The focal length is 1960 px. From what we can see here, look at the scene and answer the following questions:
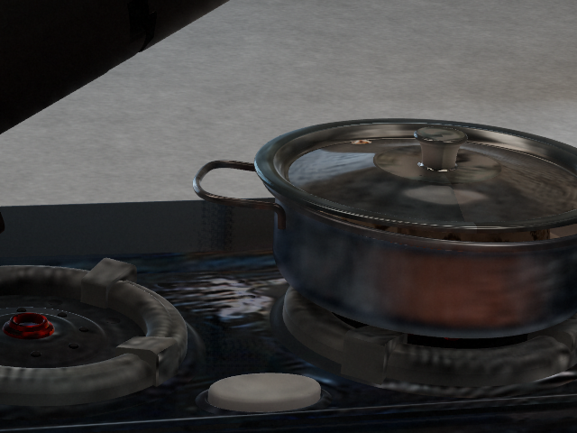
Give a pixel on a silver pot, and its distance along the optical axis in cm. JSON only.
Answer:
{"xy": [370, 267], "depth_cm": 49.7}

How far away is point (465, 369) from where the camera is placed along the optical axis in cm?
50.3

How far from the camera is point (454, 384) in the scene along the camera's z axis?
50.3 cm

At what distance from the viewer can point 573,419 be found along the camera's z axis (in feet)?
1.608

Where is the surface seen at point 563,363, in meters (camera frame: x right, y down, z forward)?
(0.073, 0.039, 0.516)

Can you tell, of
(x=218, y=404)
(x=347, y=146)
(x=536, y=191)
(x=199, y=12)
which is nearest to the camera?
(x=199, y=12)

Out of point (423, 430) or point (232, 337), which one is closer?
point (423, 430)

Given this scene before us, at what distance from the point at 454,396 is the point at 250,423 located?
59mm

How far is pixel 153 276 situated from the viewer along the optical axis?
566 millimetres

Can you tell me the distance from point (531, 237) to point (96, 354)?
0.118m

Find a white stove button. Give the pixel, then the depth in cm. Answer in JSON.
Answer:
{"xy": [298, 389], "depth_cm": 48.9}

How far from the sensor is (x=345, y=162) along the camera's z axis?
532 mm

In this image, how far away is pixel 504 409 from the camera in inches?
19.28

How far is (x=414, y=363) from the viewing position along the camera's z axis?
1.651 feet

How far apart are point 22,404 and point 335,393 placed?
0.262ft

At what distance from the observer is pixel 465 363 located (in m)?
0.503

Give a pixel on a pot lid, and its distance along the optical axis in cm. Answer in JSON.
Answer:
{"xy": [475, 171], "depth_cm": 52.5}

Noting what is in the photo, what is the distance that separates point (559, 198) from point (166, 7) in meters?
0.134

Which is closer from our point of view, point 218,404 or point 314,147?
point 218,404

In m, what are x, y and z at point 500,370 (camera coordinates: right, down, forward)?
(0.055, 0.040, 0.505)
